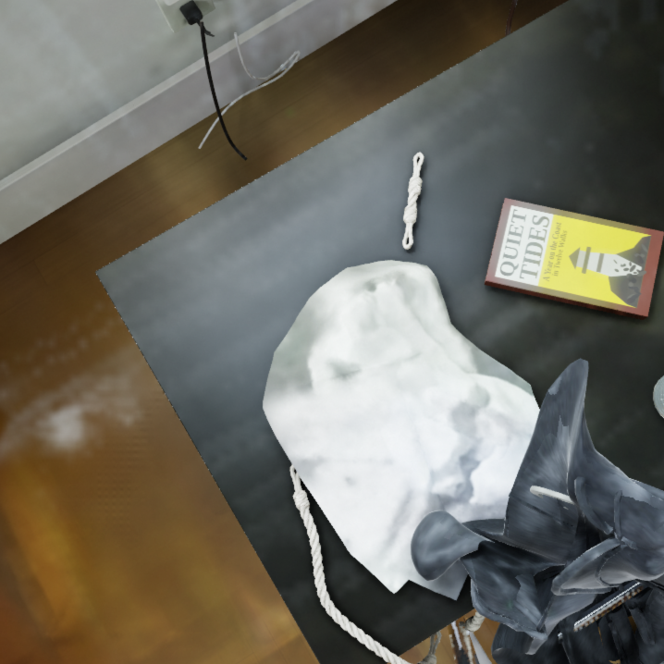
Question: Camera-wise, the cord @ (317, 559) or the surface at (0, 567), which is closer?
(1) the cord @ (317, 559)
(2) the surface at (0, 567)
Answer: 1

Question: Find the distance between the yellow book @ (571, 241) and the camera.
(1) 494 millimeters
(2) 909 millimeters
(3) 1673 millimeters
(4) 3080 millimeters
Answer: 2

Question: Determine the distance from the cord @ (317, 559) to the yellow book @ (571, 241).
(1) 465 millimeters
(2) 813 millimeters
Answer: 1

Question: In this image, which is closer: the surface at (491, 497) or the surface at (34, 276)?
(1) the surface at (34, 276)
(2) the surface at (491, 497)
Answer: 2

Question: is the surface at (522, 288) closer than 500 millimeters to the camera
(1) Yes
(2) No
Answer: 2

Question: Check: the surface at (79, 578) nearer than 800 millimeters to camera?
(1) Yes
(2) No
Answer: 2

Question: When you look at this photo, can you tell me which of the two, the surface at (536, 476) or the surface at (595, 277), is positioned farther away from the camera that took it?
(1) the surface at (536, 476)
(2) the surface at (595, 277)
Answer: 2

